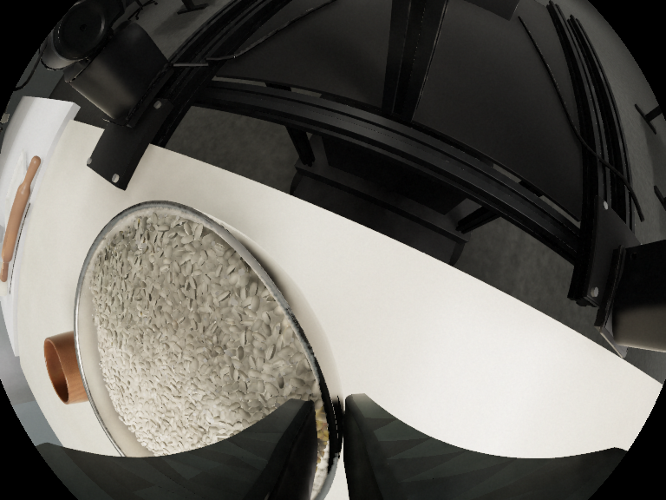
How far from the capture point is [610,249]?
13.6 centimetres

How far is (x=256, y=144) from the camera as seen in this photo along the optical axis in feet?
3.354

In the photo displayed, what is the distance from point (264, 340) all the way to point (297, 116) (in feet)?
0.750

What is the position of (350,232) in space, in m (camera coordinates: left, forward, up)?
(-0.012, 0.169, 0.012)

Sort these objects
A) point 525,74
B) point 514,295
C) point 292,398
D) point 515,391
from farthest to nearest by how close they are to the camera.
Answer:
1. point 514,295
2. point 525,74
3. point 515,391
4. point 292,398

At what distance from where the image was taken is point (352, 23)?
23.1cm

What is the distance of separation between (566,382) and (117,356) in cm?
33.7

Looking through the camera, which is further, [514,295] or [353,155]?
[514,295]

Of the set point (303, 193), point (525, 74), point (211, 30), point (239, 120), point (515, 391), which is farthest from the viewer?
point (239, 120)

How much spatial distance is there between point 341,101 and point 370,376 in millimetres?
480

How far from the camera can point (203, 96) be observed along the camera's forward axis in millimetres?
241

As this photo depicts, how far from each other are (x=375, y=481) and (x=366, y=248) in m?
0.151

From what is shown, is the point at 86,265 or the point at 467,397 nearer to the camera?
the point at 86,265

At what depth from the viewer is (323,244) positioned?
0.170 m

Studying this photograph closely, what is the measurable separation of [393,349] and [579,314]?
1.386m

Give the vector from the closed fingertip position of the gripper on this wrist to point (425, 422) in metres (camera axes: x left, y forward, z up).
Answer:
(-0.071, 0.082, -0.077)

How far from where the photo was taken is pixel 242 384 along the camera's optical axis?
0.062m

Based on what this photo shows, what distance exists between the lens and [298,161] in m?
0.729

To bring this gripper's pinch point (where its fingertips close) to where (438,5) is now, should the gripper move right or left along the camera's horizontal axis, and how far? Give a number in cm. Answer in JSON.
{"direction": "right", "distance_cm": 5.8}

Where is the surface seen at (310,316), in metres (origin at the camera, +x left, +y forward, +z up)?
(0.006, 0.063, -0.017)

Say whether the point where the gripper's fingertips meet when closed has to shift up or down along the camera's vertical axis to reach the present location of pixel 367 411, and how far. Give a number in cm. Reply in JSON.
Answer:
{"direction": "up", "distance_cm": 1.7}

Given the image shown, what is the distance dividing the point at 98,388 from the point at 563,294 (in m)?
1.433

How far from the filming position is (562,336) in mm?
140

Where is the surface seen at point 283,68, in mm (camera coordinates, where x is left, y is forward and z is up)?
(58, 227, 210)

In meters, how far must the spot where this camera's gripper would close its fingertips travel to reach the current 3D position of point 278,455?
0.044

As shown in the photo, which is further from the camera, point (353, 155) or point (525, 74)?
point (353, 155)

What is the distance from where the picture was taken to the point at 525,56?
205mm
